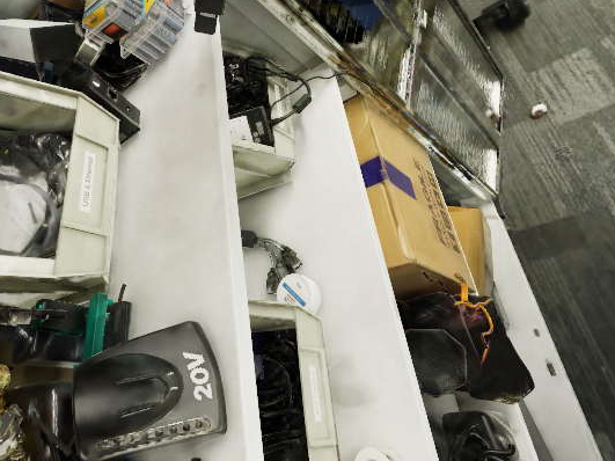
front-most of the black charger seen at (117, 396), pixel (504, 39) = The black charger seen at (117, 396).
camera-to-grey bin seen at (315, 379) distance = 61.3 centimetres.
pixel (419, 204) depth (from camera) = 92.2 centimetres.
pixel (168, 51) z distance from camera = 52.4 centimetres.
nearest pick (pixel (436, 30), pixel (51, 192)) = Pixel (51, 192).
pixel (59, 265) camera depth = 38.3 centimetres.
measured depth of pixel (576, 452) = 128.9 centimetres.
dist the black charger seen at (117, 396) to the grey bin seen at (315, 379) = 30.5 centimetres.
